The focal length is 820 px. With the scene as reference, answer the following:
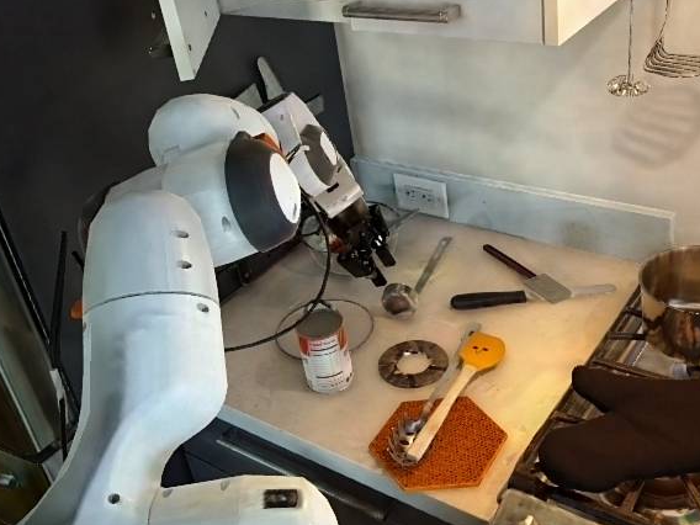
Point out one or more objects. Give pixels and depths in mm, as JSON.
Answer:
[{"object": "yellow spatula", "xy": [473, 358], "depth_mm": 1273}, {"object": "brown oven mitt", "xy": [650, 440], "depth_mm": 1000}]

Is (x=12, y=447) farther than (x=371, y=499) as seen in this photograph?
Yes

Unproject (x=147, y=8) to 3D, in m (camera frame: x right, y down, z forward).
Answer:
(-0.313, -0.394, 1.271)

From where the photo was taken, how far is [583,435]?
1018 millimetres

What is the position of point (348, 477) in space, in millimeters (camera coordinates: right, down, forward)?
(-3, 319, 1227)

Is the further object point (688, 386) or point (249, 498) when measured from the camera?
point (688, 386)

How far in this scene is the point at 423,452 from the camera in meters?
1.098

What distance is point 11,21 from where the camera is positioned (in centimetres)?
110.8

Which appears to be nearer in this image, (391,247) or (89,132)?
(89,132)

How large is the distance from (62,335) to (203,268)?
70.7 cm

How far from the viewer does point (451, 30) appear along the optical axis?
3.556ft

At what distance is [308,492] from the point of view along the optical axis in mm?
601

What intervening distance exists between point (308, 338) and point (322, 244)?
0.436m

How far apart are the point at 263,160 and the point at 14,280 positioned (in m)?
0.625

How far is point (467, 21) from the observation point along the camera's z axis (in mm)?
1063

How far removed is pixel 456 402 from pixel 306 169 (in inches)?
16.06

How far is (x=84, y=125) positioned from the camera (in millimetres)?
1232

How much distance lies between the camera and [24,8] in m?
1.117
